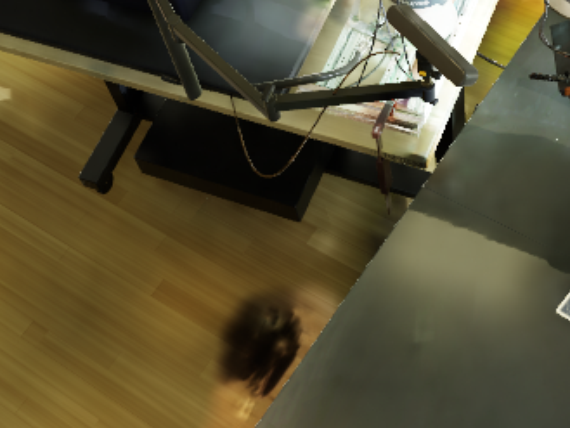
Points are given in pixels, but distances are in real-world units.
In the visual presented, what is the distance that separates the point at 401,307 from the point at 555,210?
14.03 inches

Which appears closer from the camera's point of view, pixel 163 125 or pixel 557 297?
pixel 557 297

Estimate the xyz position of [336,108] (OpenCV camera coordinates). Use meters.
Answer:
(0.106, -0.217, 2.211)

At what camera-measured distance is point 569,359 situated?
1968 mm

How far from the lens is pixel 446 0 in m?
2.166

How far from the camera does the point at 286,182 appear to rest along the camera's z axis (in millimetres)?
2860

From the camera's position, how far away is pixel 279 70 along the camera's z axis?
228.6 cm

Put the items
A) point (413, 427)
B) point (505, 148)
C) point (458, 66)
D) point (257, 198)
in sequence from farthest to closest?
point (257, 198) → point (505, 148) → point (413, 427) → point (458, 66)

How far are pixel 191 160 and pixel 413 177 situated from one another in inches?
23.69

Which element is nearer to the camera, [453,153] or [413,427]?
[413,427]

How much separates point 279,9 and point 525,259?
2.519 ft

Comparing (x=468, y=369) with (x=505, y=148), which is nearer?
(x=468, y=369)

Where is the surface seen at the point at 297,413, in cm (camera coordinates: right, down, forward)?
(2.1, 36.3, 199.9)

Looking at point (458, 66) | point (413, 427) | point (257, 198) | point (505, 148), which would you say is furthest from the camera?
point (257, 198)

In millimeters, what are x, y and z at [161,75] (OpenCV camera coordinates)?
(-270, -304, 2350)

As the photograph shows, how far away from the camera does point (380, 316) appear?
6.773 ft

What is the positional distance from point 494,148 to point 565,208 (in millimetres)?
192

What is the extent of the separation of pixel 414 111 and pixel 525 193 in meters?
0.269

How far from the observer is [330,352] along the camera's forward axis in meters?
2.045

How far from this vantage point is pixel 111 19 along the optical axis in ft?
7.984

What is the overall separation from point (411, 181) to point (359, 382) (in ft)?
3.282

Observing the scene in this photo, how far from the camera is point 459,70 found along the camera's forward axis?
151.6 cm

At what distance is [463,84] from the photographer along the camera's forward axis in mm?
1519
